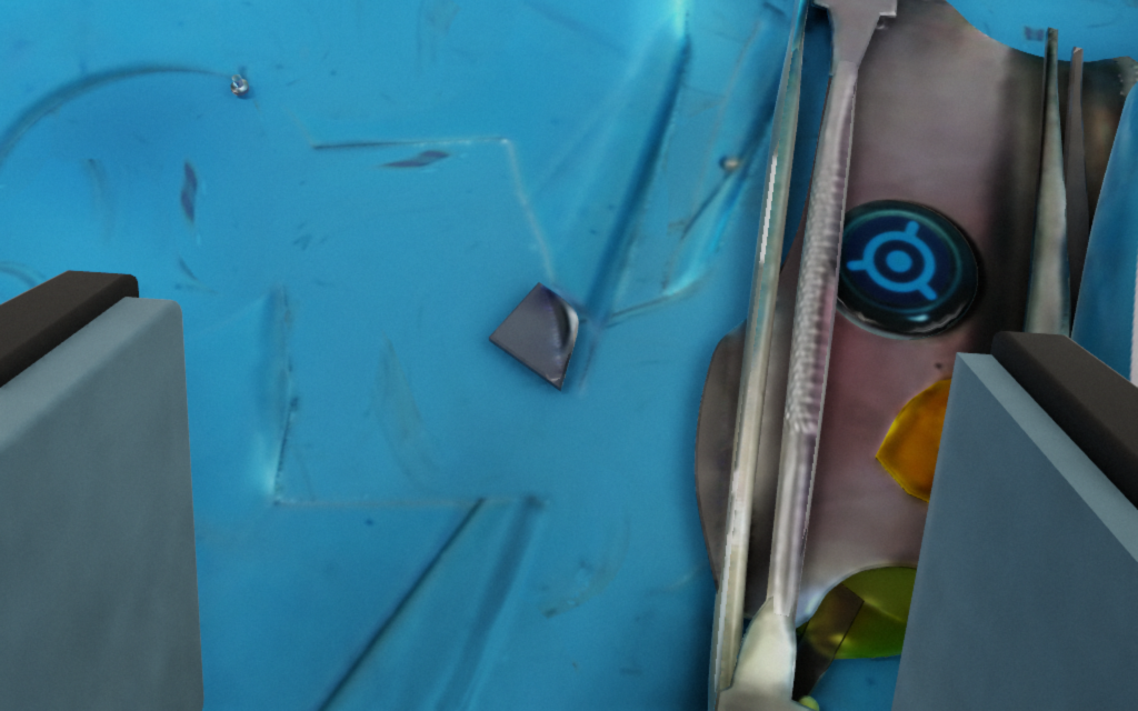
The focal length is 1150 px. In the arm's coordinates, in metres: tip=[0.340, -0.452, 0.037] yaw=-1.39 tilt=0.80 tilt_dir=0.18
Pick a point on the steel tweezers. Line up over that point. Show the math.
Steel tweezers: pixel (1055, 292)
Where the gripper would land: (547, 696)
Error right in the picture ≈ 0.055 m
Error up in the picture ≈ 0.047 m
Picture right, in the arm's axes = (cos(yaw), sin(yaw)) = (cos(-1.39), sin(-1.39)) = (0.180, -0.984)
Picture up, in the arm's axes = (-sin(yaw), cos(yaw)) = (0.984, 0.180)
Move = error right × picture right + error up × picture up = 0.055 × (0.180, -0.984) + 0.047 × (0.984, 0.180) = (0.056, -0.046) m
Goal = tip + move = (0.340, -0.452) + (0.056, -0.046) = (0.396, -0.498) m
Distance to move = √(0.056² + (-0.046)²) = 0.072 m
Already lined up (within 0.02 m)? 0.072 ≥ 0.02, so no
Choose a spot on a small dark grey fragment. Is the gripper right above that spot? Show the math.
Small dark grey fragment: pixel (530, 324)
Where the gripper would land: (547, 696)
Error right in the picture ≈ -0.004 m
Error up in the picture ≈ 0.042 m
Picture right, in the arm's axes = (cos(yaw), sin(yaw)) = (cos(-1.39), sin(-1.39)) = (0.180, -0.984)
Picture up, in the arm's axes = (-sin(yaw), cos(yaw)) = (0.984, 0.180)
Move = error right × picture right + error up × picture up = -0.004 × (0.180, -0.984) + 0.042 × (0.984, 0.180) = (0.041, 0.011) m
Goal = tip + move = (0.340, -0.452) + (0.041, 0.011) = (0.381, -0.441) m
Distance to move = √(0.041² + 0.011²) = 0.042 m
Lined up (within 0.02 m)? 0.042 ≥ 0.02, so no
